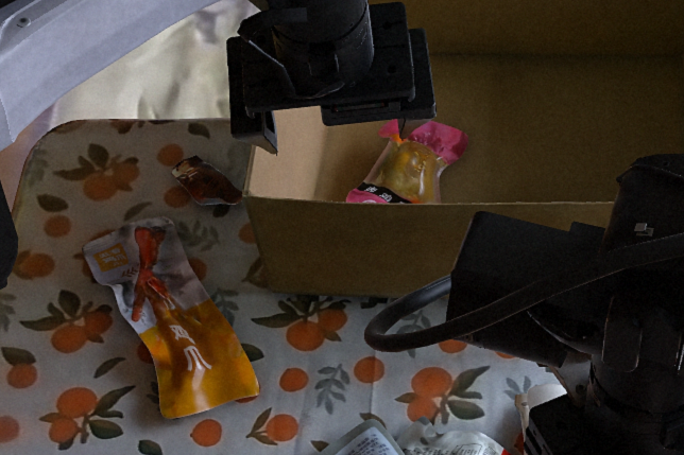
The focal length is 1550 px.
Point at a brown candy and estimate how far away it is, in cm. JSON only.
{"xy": [200, 188], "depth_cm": 119.1}
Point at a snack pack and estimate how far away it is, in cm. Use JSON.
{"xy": [209, 380], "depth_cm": 108.3}
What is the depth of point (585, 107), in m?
1.203
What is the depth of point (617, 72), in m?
1.221
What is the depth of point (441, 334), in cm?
67.9
